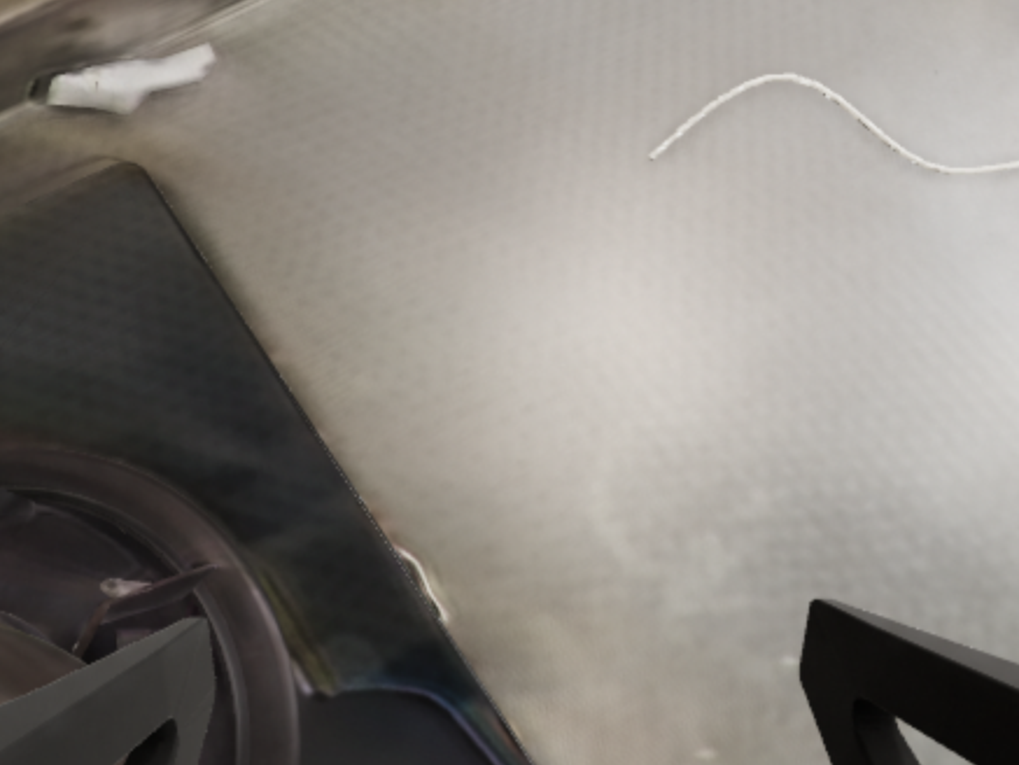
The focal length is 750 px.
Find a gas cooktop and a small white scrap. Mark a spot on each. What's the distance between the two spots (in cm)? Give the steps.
Gas cooktop: at (392, 703), depth ≈ 29.8 cm
Small white scrap: at (152, 73), depth ≈ 39.9 cm
Offset in the image plane ≈ 32.2 cm
Depth offset = 39.9 - 29.8 = 10.1 cm
Distance = √(offset in the image plane² + depth offset²) = √(32.2² + 10.1²) = 33.7 cm
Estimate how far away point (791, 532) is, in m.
0.33
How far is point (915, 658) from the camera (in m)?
0.09
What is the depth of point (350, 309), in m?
0.36
